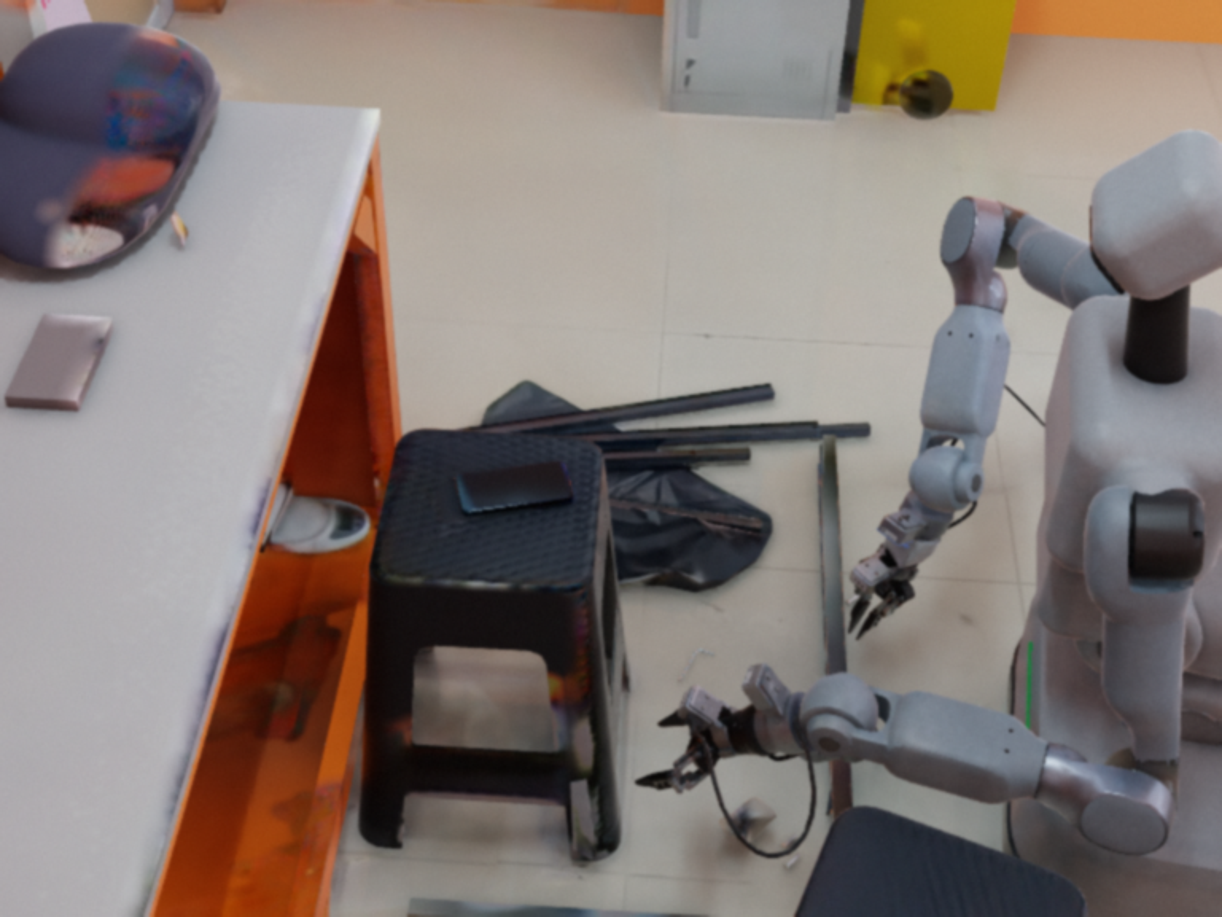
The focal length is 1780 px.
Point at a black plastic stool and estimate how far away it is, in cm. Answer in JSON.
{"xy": [420, 548], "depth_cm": 222.8}
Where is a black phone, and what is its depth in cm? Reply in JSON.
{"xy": [527, 481], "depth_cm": 230.6}
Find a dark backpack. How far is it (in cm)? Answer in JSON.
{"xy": [88, 144], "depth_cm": 208.6}
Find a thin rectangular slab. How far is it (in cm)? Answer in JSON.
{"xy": [73, 362], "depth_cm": 189.4}
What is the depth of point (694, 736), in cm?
229.7
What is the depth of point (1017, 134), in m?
3.888
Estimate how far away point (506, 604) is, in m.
2.201
